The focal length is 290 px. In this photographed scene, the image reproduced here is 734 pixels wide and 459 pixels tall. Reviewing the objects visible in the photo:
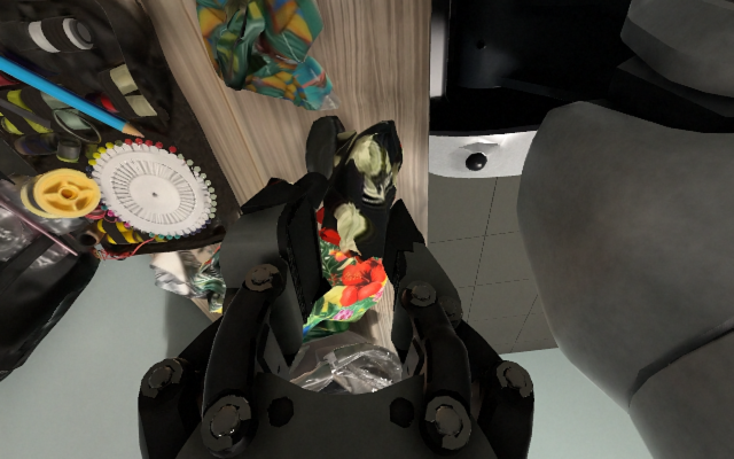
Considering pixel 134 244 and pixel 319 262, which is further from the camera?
pixel 134 244

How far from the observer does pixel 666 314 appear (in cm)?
12.4

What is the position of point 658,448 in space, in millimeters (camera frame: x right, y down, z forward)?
(139, 104, 137)

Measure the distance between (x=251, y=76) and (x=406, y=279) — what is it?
0.558ft

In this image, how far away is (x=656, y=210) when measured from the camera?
12.5 cm

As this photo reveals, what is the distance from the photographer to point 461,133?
0.64 metres

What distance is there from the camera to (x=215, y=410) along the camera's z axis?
0.182ft

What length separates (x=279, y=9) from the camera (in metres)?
0.16

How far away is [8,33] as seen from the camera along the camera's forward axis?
159 mm

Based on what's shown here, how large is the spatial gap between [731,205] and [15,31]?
13.78 inches

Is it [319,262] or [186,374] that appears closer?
[186,374]

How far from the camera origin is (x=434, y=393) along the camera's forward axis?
6.0cm

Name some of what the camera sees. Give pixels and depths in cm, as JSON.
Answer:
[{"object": "white pin wheel", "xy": [143, 189], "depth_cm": 21.5}, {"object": "teal patterned fabric scrap", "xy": [247, 29], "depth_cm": 15.4}, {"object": "small white thread spool", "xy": [77, 29], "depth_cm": 15.8}, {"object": "blue pencil", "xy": [67, 94], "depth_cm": 17.4}]

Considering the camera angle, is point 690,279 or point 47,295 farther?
point 47,295

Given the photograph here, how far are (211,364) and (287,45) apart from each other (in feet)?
0.55

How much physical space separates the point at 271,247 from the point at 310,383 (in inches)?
11.01

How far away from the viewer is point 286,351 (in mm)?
103

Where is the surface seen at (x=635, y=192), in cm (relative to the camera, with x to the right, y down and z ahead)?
(12.5, -1.7, 13.3)
